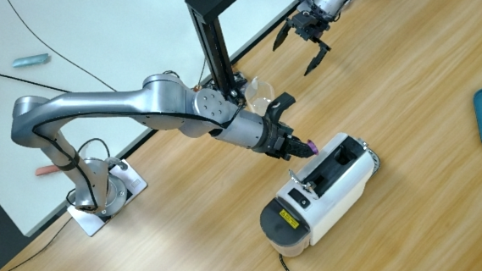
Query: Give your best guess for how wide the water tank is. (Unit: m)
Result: 0.076 meters
